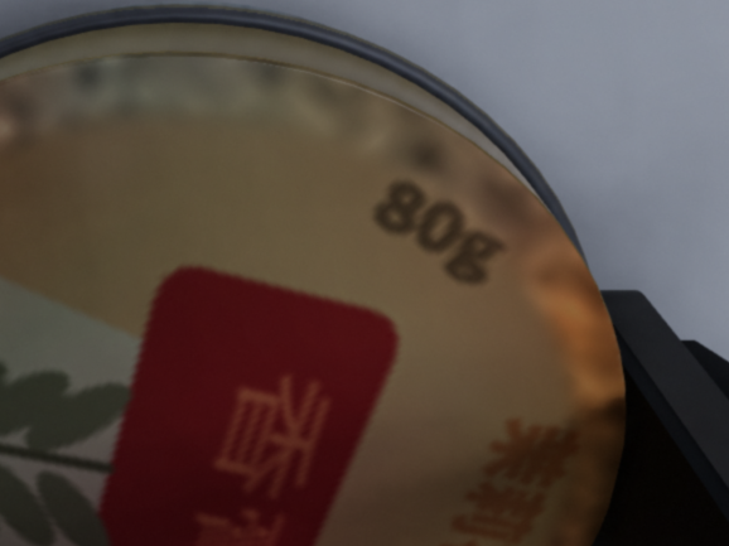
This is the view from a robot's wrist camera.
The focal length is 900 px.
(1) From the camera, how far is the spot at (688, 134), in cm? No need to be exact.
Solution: 12 cm
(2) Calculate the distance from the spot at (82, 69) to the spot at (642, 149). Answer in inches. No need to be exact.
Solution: 3 in
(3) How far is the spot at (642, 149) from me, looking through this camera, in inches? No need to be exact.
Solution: 5 in
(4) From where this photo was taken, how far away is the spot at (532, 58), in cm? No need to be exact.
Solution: 11 cm
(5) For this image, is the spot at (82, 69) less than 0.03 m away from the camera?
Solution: nope
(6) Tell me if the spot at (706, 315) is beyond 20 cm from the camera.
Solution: nope
